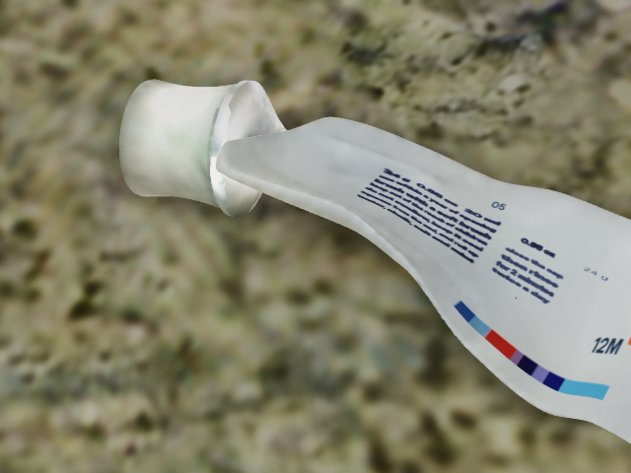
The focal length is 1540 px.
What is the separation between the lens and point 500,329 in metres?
0.337

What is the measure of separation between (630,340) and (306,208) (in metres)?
0.077

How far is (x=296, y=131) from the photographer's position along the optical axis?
0.373m

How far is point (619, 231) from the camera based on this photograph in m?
0.349

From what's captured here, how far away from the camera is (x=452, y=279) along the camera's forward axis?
339 mm

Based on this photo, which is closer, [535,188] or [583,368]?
[583,368]

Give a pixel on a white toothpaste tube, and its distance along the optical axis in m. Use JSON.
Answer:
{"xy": [441, 218], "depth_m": 0.353}

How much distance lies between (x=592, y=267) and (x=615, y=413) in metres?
0.036

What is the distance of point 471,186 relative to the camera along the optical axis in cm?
36.2

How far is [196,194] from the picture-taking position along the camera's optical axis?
1.197 ft

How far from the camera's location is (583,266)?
0.347 meters

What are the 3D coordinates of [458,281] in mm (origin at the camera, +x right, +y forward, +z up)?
(32, 340, -10)

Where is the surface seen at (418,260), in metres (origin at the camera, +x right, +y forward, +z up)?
(0.022, 0.333, -0.005)

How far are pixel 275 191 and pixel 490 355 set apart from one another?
5.9 cm

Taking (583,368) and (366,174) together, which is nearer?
(583,368)

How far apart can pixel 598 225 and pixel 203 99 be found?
0.096m

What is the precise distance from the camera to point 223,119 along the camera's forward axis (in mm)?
353
